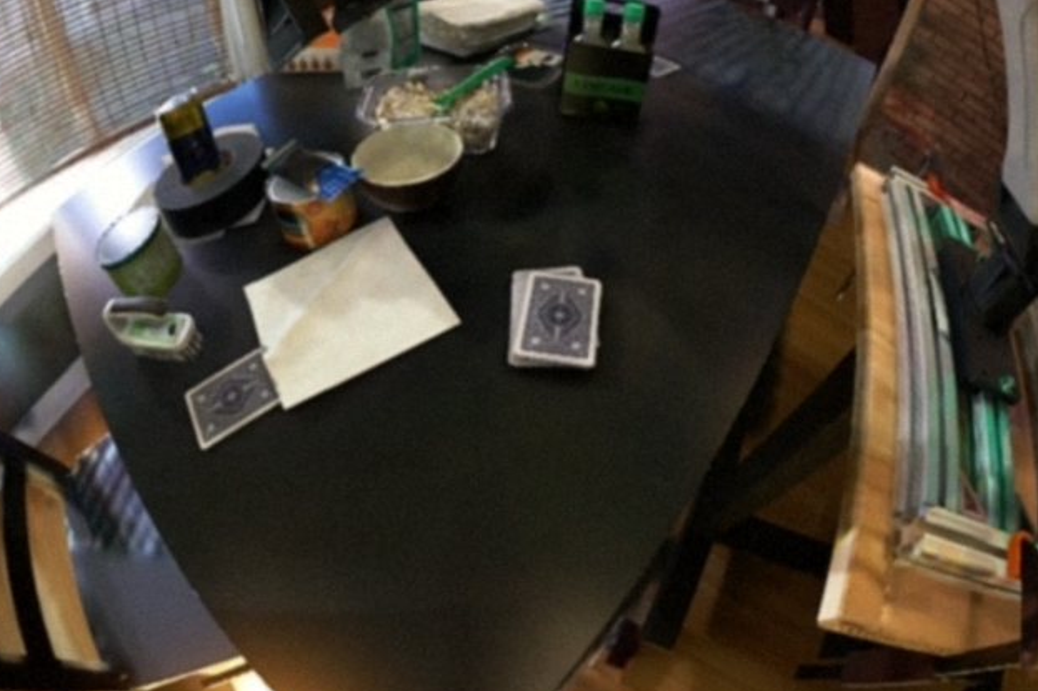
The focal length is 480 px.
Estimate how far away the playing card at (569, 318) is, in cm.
39.2
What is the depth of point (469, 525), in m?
0.30
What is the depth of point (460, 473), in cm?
32.1
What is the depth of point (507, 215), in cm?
48.9
